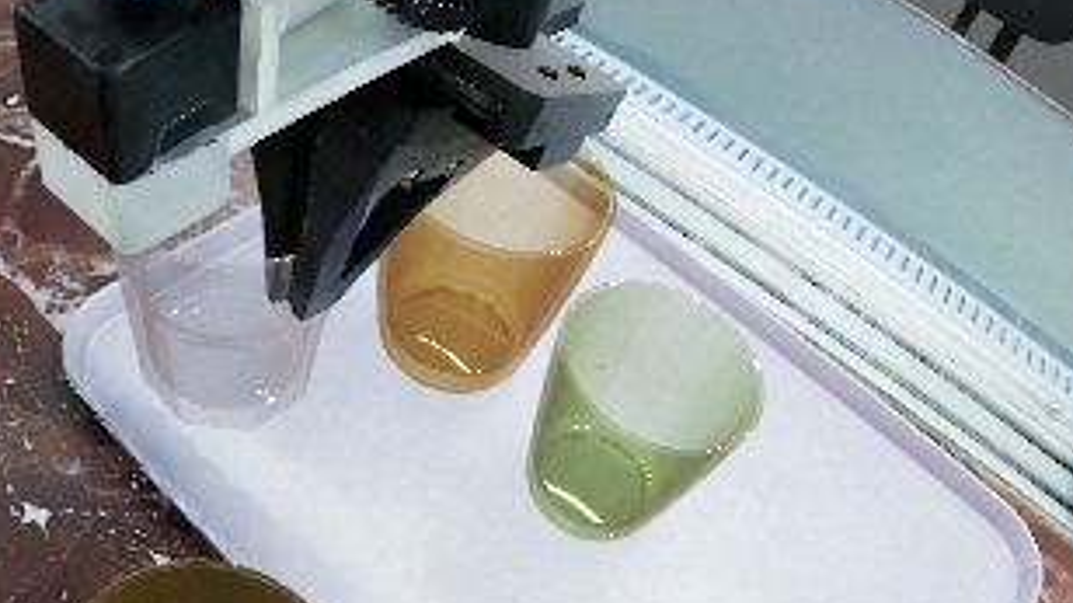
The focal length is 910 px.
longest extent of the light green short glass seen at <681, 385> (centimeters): 9.4
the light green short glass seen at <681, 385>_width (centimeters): 6.7
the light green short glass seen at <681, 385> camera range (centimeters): 34.0
